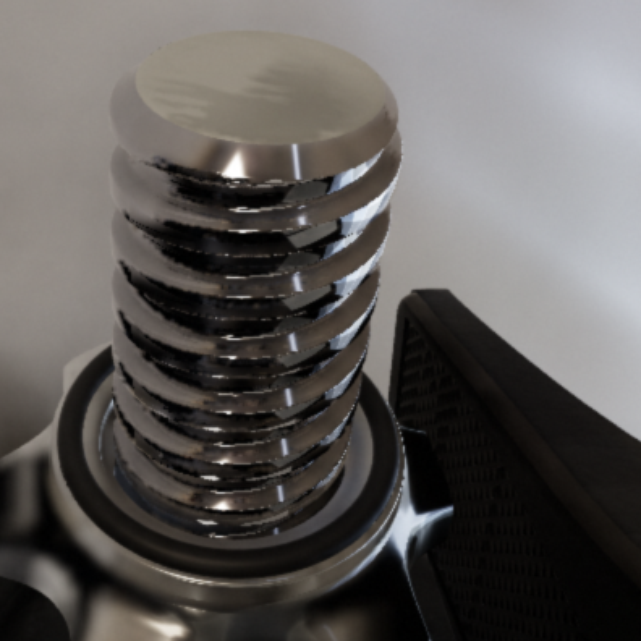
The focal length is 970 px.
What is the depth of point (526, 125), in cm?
17.9
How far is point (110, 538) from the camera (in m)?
0.090
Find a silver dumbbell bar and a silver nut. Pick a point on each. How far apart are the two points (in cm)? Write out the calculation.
Silver dumbbell bar: at (280, 295), depth ≈ 7.6 cm
Silver nut: at (224, 635), depth ≈ 8.8 cm
Gap in the image plane ≈ 3.2 cm
Depth gap = 8.8 − 7.6 = 1.2 cm
Distance = √(gap in the image plane² + depth gap²) = √(3.2² + 1.2²) = 3.4 cm
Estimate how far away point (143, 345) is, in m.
0.084
